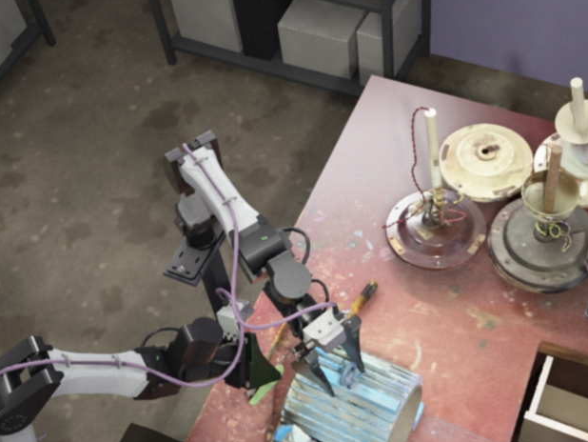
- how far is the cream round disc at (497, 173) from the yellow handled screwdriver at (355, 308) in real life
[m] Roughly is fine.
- 0.4 metres
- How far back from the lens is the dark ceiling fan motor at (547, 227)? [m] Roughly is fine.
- 1.7 metres
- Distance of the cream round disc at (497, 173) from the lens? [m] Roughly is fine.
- 1.9 metres
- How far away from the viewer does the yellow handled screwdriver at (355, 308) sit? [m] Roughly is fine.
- 1.8 metres
